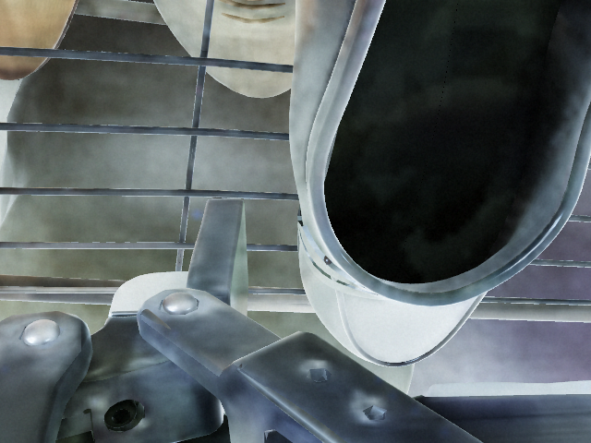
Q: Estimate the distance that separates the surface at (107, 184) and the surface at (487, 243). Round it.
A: 0.25 m
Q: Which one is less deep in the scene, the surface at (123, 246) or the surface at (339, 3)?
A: the surface at (339, 3)
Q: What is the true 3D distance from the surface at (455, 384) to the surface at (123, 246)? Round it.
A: 0.24 m
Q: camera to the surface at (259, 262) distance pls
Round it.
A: 0.48 m
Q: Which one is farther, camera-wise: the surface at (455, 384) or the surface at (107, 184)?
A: the surface at (107, 184)
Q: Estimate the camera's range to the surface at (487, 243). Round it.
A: 0.34 m
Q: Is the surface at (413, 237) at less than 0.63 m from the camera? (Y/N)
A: Y
